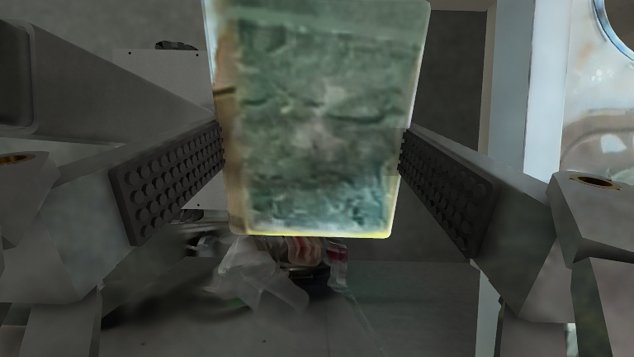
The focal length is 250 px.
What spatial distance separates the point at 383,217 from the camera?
12.2cm

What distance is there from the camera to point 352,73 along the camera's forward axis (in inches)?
3.80

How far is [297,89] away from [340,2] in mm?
33

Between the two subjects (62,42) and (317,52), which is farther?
(62,42)

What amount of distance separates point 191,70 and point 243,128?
36.18 inches

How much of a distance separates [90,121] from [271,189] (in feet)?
1.433

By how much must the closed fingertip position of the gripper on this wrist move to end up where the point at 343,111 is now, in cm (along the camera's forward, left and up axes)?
(-2.9, -1.3, 0.5)

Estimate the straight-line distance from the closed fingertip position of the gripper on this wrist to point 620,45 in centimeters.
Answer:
40.1

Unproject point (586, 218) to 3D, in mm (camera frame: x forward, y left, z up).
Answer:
(29, -32, -5)

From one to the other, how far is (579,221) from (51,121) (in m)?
0.493

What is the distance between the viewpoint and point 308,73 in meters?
0.097

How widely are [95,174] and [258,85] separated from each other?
0.065m

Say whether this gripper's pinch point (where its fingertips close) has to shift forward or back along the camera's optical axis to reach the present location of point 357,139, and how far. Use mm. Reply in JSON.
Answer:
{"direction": "back", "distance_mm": 24}

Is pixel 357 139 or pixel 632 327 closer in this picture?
pixel 632 327

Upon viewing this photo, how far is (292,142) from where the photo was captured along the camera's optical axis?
10.7 cm

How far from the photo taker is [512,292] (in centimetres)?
4.8

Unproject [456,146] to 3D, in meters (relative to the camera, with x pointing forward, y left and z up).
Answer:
(0.077, -0.043, 0.010)

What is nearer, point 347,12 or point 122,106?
point 347,12

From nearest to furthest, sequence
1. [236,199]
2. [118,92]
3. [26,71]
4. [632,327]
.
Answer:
[632,327]
[236,199]
[26,71]
[118,92]

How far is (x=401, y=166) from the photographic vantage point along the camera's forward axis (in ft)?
0.353

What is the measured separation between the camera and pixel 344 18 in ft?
0.293

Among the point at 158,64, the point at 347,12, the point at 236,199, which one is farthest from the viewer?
the point at 158,64

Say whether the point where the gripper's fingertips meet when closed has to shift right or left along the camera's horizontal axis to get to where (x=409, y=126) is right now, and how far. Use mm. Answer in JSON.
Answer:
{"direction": "right", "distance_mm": 42}

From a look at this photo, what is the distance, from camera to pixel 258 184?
0.115m

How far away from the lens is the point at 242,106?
101 millimetres

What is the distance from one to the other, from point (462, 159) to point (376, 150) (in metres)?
0.045

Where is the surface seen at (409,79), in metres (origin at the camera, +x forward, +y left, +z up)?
(0.097, -0.036, 0.039)
